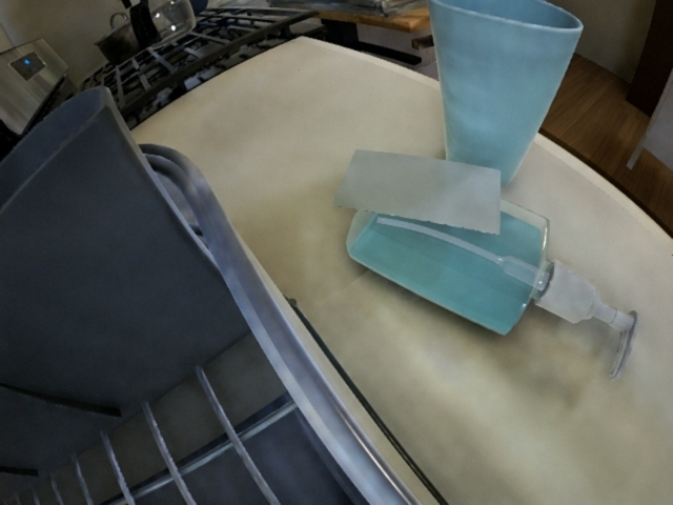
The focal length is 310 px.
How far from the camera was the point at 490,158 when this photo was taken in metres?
0.173

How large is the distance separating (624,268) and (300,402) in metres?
0.237

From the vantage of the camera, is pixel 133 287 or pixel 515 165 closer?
pixel 133 287

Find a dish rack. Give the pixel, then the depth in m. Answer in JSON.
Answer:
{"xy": [369, 464], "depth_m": 0.030}

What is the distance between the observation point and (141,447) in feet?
0.382

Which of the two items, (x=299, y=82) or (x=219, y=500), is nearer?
(x=219, y=500)

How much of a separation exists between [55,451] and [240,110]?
0.360 meters

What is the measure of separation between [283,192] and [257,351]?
0.453ft

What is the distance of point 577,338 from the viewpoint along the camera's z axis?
13.9 cm

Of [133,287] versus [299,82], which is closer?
[133,287]

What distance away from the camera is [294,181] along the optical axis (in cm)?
24.1

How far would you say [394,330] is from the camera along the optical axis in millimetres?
166

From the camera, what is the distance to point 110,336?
0.247ft

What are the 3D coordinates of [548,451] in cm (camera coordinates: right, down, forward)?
(11.1, 10.5, 11.2)

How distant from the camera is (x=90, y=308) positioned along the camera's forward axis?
64mm

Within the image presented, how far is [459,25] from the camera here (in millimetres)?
110

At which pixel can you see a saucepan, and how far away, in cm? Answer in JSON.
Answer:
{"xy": [117, 49], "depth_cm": 56.6}

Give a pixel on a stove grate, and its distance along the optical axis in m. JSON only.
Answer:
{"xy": [171, 78], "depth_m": 0.381}

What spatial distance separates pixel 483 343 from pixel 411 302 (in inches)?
1.88

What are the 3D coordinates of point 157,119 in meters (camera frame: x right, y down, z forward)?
(-0.264, -0.196, 0.374)
